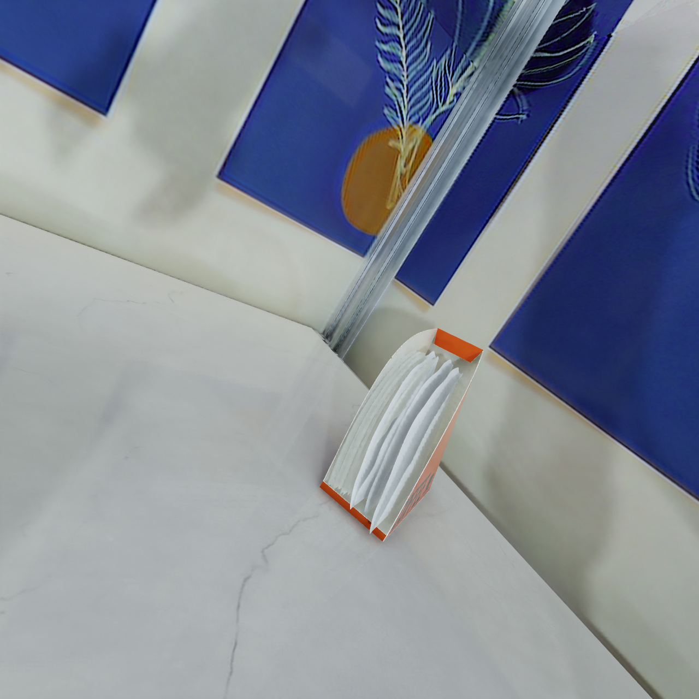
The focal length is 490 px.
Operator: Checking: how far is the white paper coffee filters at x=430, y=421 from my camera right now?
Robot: Approx. 38.7 cm.
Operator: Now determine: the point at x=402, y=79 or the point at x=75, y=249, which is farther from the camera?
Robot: The point at x=402, y=79.
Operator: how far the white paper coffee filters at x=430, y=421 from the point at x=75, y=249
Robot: Approx. 40.2 cm.
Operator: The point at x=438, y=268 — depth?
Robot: Approx. 68.2 cm.
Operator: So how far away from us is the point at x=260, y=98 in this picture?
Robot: Approx. 56.4 cm.
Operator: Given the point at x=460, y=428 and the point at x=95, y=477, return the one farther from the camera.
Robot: The point at x=460, y=428.
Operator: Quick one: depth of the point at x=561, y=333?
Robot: Approx. 52.8 cm.
